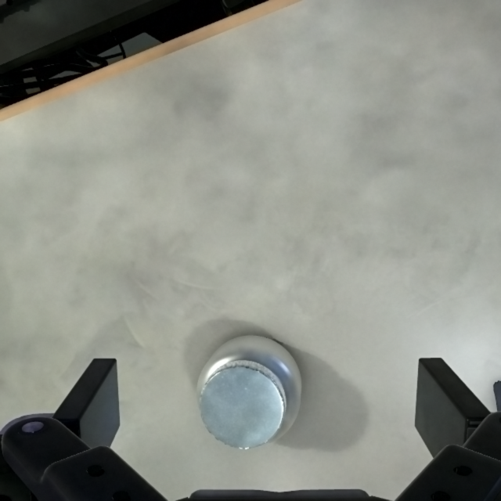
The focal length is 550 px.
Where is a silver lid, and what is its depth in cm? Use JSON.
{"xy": [249, 401], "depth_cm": 39.8}
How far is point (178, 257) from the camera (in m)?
0.459
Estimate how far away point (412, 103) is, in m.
0.423
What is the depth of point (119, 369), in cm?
47.6
